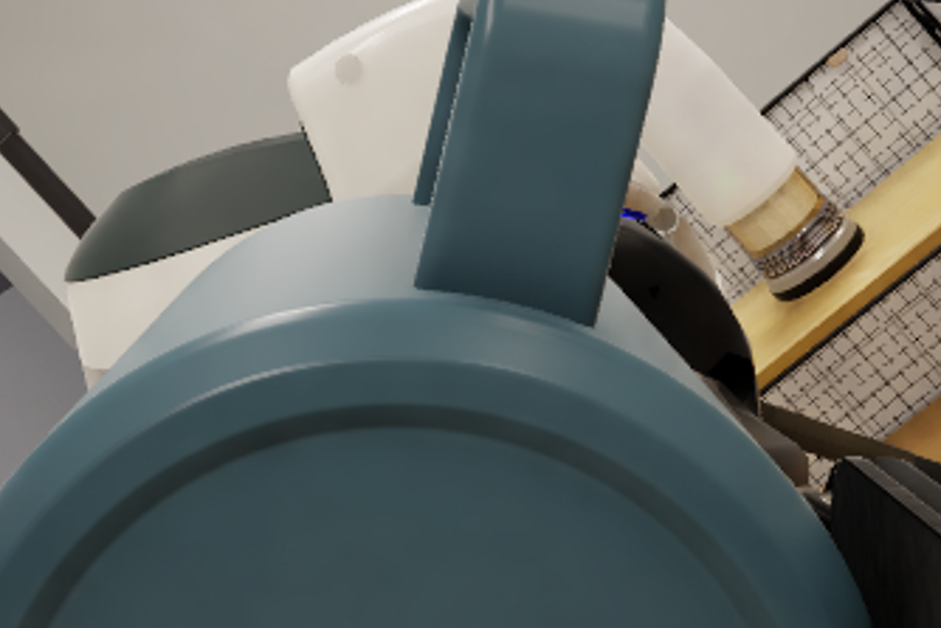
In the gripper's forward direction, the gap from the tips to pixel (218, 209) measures 276 mm.
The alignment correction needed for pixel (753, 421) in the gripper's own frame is 75 mm right and 22 mm down.
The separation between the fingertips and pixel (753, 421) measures 164 mm.
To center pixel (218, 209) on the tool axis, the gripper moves 42 mm left and 8 mm up.
